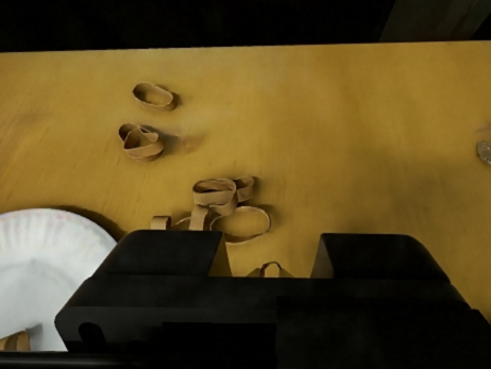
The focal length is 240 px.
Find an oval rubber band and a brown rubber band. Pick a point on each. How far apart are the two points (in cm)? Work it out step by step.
Oval rubber band: at (248, 208), depth ≈ 20.7 cm
Brown rubber band: at (162, 108), depth ≈ 26.6 cm
Difference across the image ≈ 13.8 cm
Depth difference = 26.6 - 20.7 = 5.9 cm
Distance = √(difference across the image² + depth difference²) = √(13.8² + 5.9²) = 15.0 cm
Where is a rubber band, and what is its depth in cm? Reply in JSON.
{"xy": [222, 198], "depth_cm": 20.7}
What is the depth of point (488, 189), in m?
0.22
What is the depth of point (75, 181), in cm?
23.7
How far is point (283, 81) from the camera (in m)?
0.29
